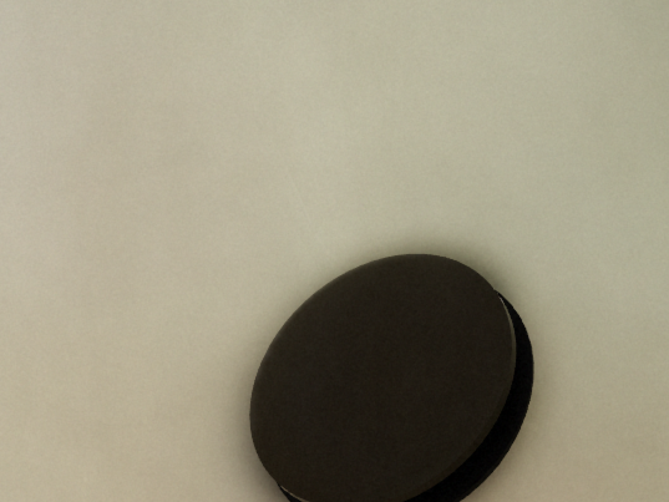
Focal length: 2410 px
Query: Depth reading at the black drain stopper at 350,366, in inches?
Result: 21.4 inches
Query: From where this photo was taken, how far away is the point at 305,218, in inches?
Result: 23.6 inches
Query: What's the camera depth reading for the point at 41,466, in inches?
Result: 23.1 inches
Query: How far is the point at 167,197 from me, looking through this camera, in inches?
Result: 24.6 inches
Query: How far into the scene is the point at 601,100, counting from the camera, in inches?
Result: 22.5 inches
Query: Does the point at 503,115 fall at a range of less than 16 inches from the camera?
Result: no
Query: Work out how far the point at 349,434 is from the camera's viewpoint. I need it in inches.
Result: 21.0 inches
